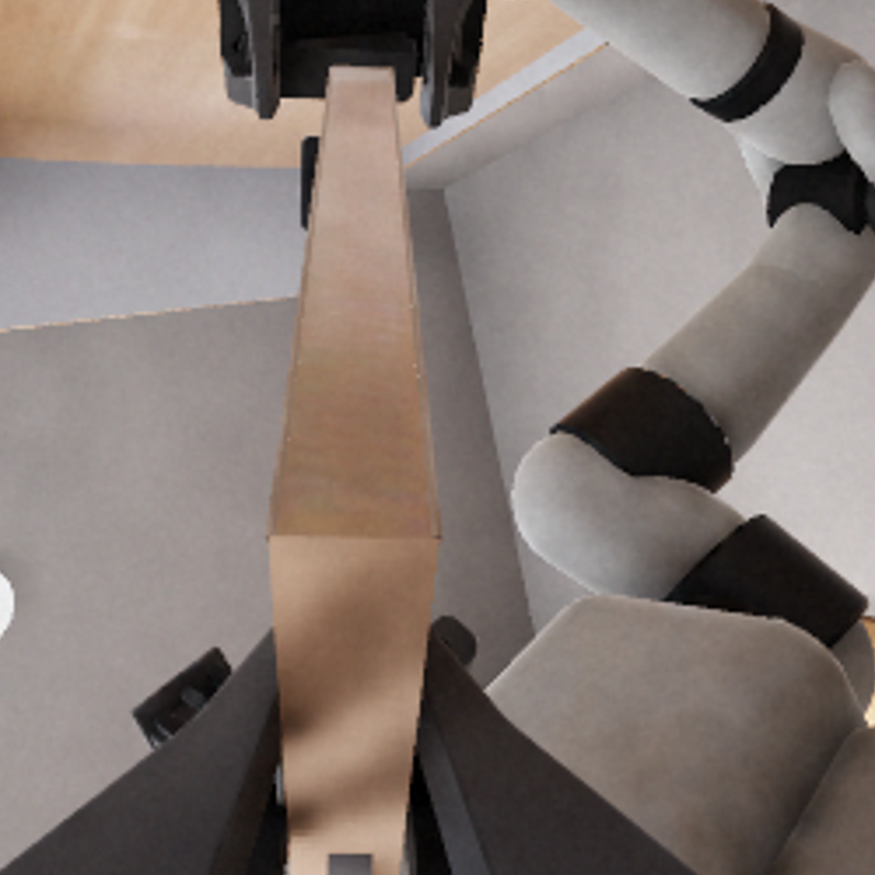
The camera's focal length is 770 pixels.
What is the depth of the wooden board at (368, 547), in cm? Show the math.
Real size ~ 1.5 cm
Opposite edges: (269, 547), (436, 547)
Size in the image = 436 - 269 = 167 px
Distance from the camera = focal length * real size / size in the image = 770 * 1.5 / 167 = 6.9 cm
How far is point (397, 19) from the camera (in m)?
0.302
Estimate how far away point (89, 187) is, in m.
1.688
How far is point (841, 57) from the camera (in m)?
0.436
